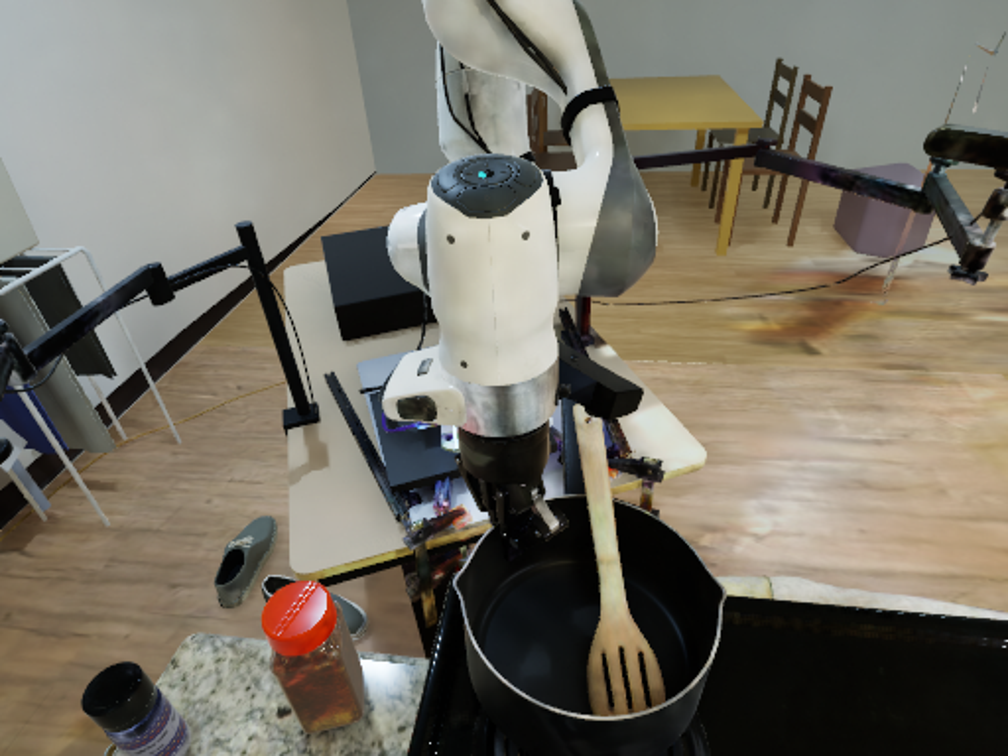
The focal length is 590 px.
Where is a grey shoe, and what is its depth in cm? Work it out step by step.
Location: (237, 560)
Endpoints: (220, 602), (267, 516)
Size in pixels = √((267 - 220)² + (602 - 516)²) = 98 px
True size ≈ 29.1 cm
Distance from the camera = focal length · true size / size in pixels = 590 · 29.1 / 98 = 175.2 cm
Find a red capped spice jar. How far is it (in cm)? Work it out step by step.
Location: (325, 705)
Endpoints: (278, 685), (357, 657)
Size in pixels = √((357 - 278)² + (685 - 657)²) = 84 px
True size ≈ 7.6 cm
Distance from the camera = focal length · true size / size in pixels = 590 · 7.6 / 84 = 53.4 cm
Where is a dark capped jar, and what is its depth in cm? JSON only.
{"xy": [156, 729], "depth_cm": 49.2}
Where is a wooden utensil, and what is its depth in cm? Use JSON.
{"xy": [615, 613], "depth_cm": 49.3}
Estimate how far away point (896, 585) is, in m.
1.58
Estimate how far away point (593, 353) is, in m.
1.21
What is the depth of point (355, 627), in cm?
151.5
